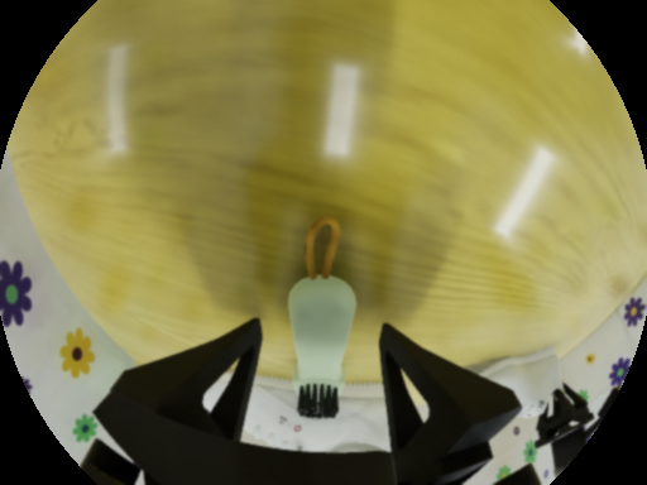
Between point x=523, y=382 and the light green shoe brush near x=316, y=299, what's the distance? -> 29.4 cm.
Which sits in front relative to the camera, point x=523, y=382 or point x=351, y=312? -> Point x=351, y=312.
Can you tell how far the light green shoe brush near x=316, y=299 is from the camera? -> 8.1 cm.
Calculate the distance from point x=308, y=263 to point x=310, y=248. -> 0.6 cm.
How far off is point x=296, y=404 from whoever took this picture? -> 17.9 cm.
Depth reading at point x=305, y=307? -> 8.4 cm.
